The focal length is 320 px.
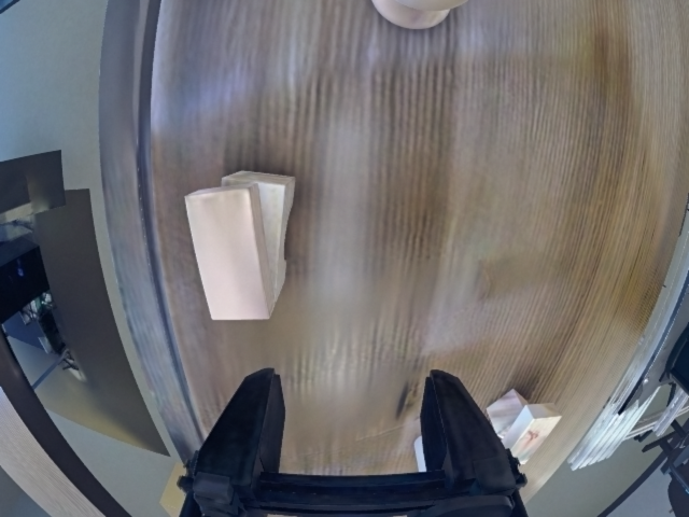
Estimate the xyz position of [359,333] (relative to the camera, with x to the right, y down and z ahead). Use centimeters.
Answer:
(0.9, 4.6, 19.5)

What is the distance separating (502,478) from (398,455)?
0.218 m

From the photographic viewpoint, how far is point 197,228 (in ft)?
0.405

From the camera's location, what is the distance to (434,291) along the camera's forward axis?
0.184m

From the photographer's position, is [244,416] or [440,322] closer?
[244,416]

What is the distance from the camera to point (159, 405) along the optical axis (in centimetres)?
22.0

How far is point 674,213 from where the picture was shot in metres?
0.160

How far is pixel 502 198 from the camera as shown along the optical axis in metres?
0.163

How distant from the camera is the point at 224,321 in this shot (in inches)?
7.61

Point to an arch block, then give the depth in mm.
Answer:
(272, 201), 135 mm

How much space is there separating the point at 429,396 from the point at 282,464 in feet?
0.751

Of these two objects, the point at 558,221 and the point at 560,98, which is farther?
the point at 558,221

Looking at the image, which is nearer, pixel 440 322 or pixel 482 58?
pixel 482 58

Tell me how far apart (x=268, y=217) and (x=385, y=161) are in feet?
0.216

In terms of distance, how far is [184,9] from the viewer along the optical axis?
12.3 centimetres

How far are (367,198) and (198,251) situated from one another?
0.288ft

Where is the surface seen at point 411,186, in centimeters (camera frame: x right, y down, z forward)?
(3.5, -3.7, 16.2)

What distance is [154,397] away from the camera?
0.217 metres

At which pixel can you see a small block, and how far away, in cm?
(507, 403), 20.9 cm

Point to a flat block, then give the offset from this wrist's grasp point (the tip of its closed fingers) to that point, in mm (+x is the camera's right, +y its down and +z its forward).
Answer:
(227, 268), offset (-52, -47, 19)
